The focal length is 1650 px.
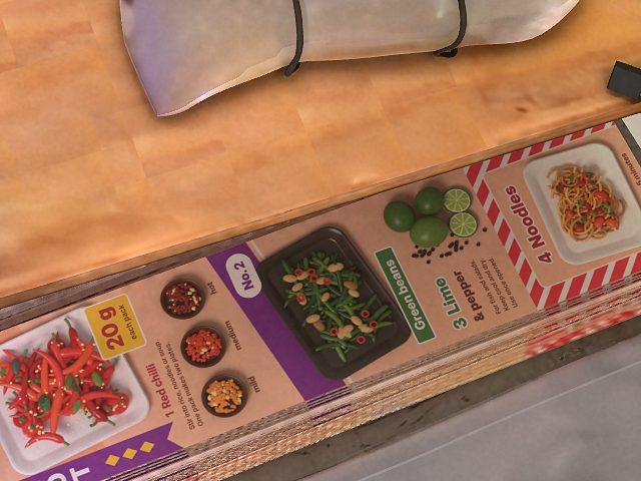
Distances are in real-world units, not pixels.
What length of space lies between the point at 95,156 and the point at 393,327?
11.87 inches

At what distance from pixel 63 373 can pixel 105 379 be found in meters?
0.028

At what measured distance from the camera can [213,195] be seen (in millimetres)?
887

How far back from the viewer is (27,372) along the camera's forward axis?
109.6 centimetres

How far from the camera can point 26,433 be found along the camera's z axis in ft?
3.531

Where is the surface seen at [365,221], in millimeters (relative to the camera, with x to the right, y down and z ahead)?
(31, -13, 1156)

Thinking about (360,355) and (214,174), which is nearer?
(214,174)

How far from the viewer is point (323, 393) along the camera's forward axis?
109.7 centimetres

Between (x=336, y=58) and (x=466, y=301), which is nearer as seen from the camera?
(x=336, y=58)

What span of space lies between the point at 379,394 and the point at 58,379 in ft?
0.714

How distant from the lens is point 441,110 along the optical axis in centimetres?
91.7

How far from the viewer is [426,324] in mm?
1122

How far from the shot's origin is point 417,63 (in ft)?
3.055

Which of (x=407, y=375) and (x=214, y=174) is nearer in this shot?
(x=214, y=174)

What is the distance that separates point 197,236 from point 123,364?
0.817 feet

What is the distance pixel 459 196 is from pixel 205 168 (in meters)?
0.317

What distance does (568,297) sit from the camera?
113.5 cm

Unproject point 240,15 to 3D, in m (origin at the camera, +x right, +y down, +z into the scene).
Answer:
(-0.044, -0.123, 0.903)

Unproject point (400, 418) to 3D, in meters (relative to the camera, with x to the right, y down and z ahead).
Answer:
(0.055, 0.124, 1.145)

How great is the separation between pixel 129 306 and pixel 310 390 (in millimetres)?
137

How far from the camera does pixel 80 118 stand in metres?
0.906
